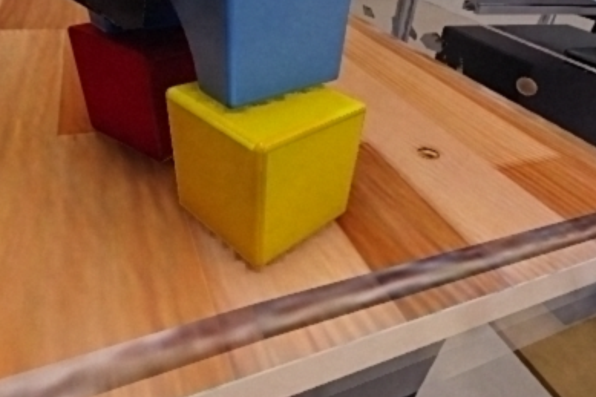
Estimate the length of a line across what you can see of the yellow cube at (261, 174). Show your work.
Actual size ≈ 3.8 cm
Edges: (176, 172), (352, 177)
Size in the image = √((352 − 176)² + (177 − 172)²) = 176 px
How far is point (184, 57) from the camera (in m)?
0.100
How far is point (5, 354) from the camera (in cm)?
6.4
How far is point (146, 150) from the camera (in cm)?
10.9
